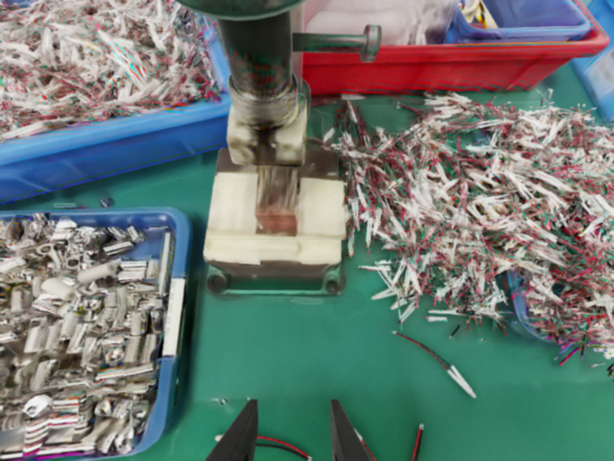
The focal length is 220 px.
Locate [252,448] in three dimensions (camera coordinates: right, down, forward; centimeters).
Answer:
(-2.0, 8.0, 7.9)

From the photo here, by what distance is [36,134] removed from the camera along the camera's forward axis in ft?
0.476

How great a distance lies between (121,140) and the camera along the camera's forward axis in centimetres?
17.2

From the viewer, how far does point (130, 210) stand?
0.575 ft

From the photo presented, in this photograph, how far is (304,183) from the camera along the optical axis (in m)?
0.167

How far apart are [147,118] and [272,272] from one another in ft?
0.475

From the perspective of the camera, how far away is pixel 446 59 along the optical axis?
8.30 inches

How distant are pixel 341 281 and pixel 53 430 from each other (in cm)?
21.2

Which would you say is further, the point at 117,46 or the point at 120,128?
the point at 117,46

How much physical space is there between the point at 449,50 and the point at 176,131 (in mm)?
262

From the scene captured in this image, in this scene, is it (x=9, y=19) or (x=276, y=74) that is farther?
(x=9, y=19)

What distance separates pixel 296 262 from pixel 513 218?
178mm

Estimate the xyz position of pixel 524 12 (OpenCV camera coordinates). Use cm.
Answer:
(27.6, -27.7, 27.3)

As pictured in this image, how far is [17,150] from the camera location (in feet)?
0.466

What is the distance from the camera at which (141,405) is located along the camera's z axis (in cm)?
13.6

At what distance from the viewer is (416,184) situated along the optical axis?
19.0 centimetres

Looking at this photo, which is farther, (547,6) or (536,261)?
(547,6)

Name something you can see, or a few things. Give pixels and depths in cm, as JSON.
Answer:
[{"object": "red tray", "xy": [481, 65], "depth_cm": 23.2}]
